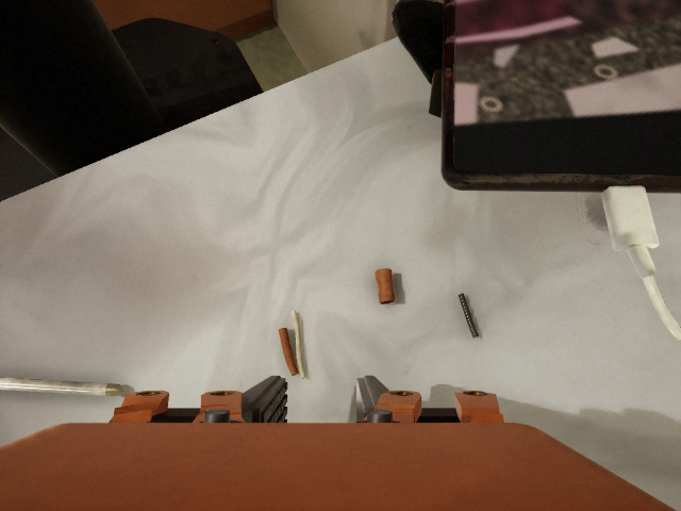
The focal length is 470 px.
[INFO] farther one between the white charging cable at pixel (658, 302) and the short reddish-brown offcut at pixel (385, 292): The short reddish-brown offcut.
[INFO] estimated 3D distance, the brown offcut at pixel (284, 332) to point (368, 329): 42 mm.
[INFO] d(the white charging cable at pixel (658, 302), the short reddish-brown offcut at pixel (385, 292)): 116 mm.
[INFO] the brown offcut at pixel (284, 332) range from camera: 236 mm.
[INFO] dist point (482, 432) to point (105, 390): 209 mm.
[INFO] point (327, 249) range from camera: 257 mm.
